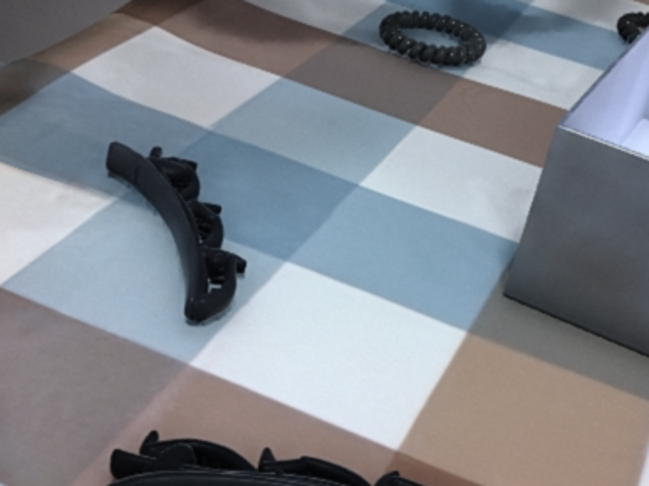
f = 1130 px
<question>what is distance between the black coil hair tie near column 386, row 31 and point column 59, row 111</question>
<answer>Just about 7 inches.</answer>
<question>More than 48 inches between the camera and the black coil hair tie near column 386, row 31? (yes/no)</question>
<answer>no</answer>
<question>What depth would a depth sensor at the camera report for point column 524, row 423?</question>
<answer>The camera is 13 inches from point column 524, row 423.</answer>
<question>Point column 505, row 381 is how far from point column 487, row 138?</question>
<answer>Just about 7 inches.</answer>
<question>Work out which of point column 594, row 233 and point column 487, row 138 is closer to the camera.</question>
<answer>Point column 594, row 233, it seems.</answer>
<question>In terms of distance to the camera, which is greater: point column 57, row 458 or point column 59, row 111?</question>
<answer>Point column 59, row 111 is the farther one.</answer>
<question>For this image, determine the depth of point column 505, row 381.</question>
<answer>The camera is 13 inches from point column 505, row 381.</answer>
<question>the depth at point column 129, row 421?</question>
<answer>It's roughly 12 inches from the lens.</answer>
